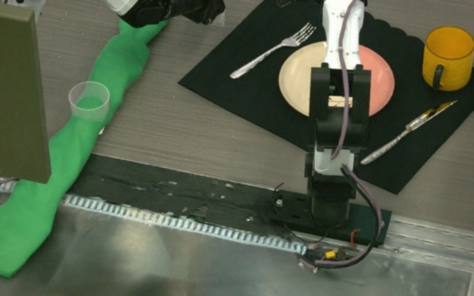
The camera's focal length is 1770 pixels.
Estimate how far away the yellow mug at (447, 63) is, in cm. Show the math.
Actual size ≈ 11.9 cm
Endpoints: (444, 90), (452, 26)
Size in pixels = √((452 - 444)² + (90 - 26)²) = 64 px
Depth = focal length × actual size / size in pixels = 1770 × 11.9 / 64 = 329.1 cm
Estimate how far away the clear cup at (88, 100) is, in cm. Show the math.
Actual size ≈ 7.1 cm
Endpoints: (69, 99), (109, 102)
Size in pixels = √((109 - 69)² + (102 - 99)²) = 40 px
Depth = focal length × actual size / size in pixels = 1770 × 7.1 / 40 = 314.2 cm
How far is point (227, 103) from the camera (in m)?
3.206
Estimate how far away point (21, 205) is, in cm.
298.8
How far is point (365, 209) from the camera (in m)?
3.012
